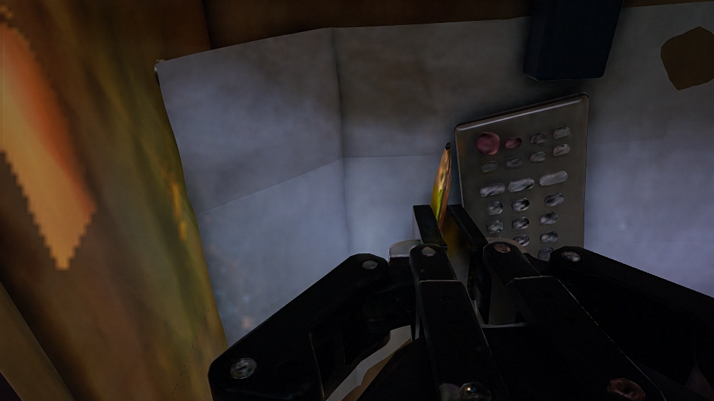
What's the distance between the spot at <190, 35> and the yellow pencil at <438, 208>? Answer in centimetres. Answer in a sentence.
The spot at <190, 35> and the yellow pencil at <438, 208> sit about 10.9 centimetres from each other.
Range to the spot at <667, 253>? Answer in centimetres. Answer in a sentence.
The spot at <667, 253> appears at a camera distance of 20.4 centimetres.
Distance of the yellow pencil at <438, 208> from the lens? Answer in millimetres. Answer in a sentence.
The yellow pencil at <438, 208> sits 158 millimetres from the camera.
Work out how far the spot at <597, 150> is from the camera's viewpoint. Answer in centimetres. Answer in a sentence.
The distance between the lens and the spot at <597, 150> is 17.9 centimetres.
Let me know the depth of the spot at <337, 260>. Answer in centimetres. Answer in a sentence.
From the lens, the spot at <337, 260> is about 20.1 centimetres away.
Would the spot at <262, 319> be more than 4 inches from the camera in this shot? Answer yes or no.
yes
